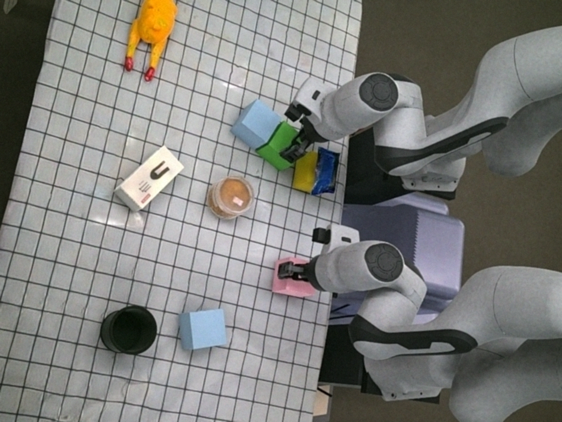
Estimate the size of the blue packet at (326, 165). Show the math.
Physical size ≈ 9.5 cm
Edge pixels: (322, 193), (329, 150)
Apparent size = √((329 - 322)² + (193 - 150)²) = 44 px
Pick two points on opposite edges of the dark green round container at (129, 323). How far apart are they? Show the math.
Physical size ≈ 8.7 cm
Edge pixels: (128, 306), (128, 354)
Apparent size = 354 - 306 = 48 px
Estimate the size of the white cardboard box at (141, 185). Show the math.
Physical size ≈ 13.6 cm
Edge pixels: (124, 202), (174, 156)
Apparent size = √((174 - 124)² + (202 - 156)²) = 68 px
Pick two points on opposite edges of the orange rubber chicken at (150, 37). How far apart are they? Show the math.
Physical size ≈ 7.7 cm
Edge pixels: (130, 29), (165, 43)
Apparent size = √((165 - 130)² + (43 - 29)²) = 38 px
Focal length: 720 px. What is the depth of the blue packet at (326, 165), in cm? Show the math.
Depth = focal length × physical size / apparent size = 720 × 9.5 / 44 = 155.5 cm
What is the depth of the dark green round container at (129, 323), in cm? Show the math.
Depth = focal length × physical size / apparent size = 720 × 8.7 / 48 = 130.5 cm
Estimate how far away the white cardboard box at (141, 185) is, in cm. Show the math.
Depth = focal length × physical size / apparent size = 720 × 13.6 / 68 = 144.0 cm
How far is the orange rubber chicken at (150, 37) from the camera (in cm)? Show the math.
Depth = focal length × physical size / apparent size = 720 × 7.7 / 38 = 145.9 cm
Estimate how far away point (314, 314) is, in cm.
158.7
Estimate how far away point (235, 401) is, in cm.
147.4
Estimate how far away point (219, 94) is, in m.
1.572
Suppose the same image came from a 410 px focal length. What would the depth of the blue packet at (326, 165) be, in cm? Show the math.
Depth = focal length × physical size / apparent size = 410 × 9.5 / 44 = 88.5 cm
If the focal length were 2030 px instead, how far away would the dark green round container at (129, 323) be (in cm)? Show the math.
Depth = focal length × physical size / apparent size = 2030 × 8.7 / 48 = 367.9 cm
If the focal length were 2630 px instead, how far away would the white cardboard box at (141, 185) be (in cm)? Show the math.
Depth = focal length × physical size / apparent size = 2630 × 13.6 / 68 = 526.0 cm
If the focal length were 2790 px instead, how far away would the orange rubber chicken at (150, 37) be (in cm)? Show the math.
Depth = focal length × physical size / apparent size = 2790 × 7.7 / 38 = 565.3 cm
